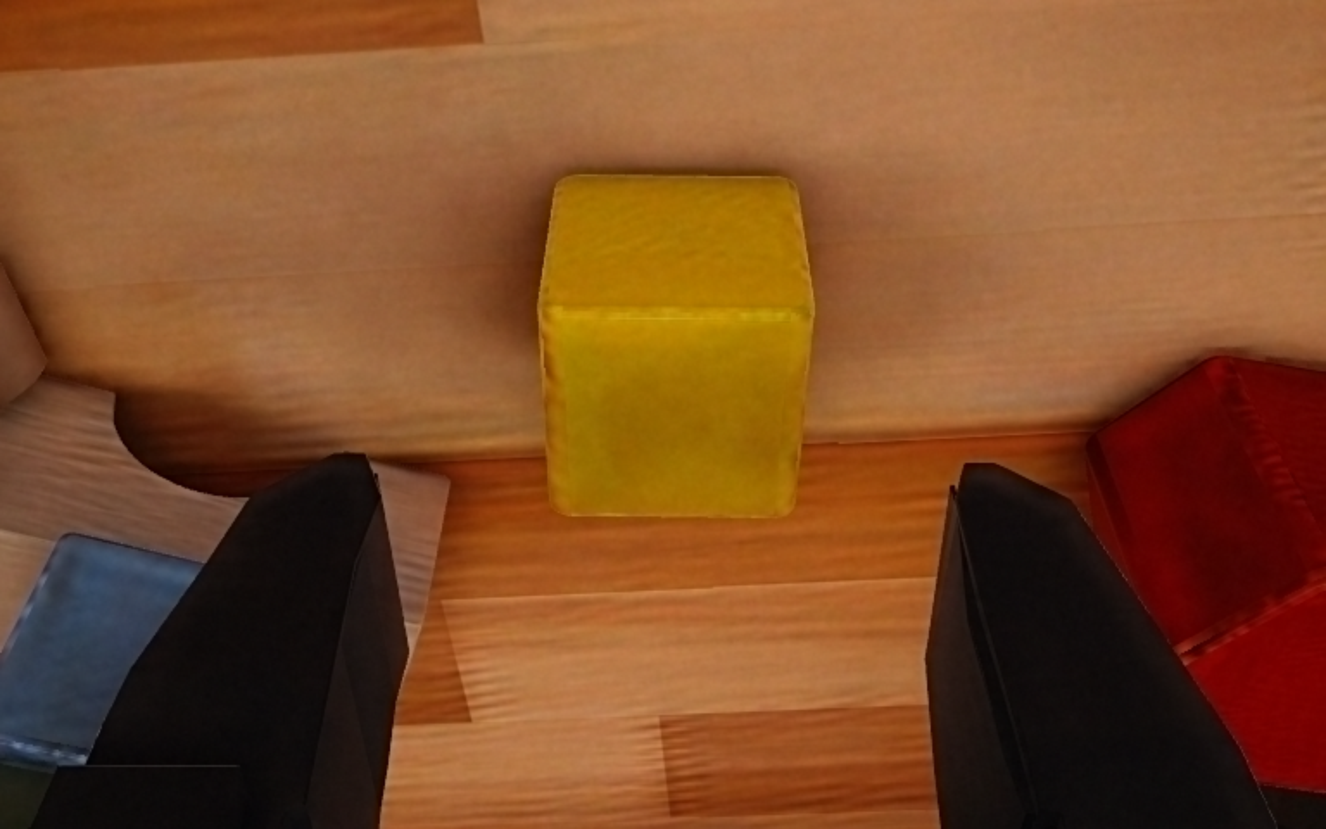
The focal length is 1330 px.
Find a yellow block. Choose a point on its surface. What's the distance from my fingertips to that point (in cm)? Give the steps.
Where the fingertips would meet: at (664, 548), depth ≈ 12.9 cm
Yellow block: at (720, 258), depth ≈ 14.3 cm
Forward = object depth - fingertip depth = 14.3 - 12.9 = 1.4 cm
Right of the fingertips ≈ 0.6 cm
Down from the fingertips ≈ -3.0 cm
Distance = √(forward² + right² + down²) = √(1.4² + 0.6² + (-3.0)²) = 3.4 cm
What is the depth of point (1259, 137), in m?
0.155
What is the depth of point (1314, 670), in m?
0.152
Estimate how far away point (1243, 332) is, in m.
0.173
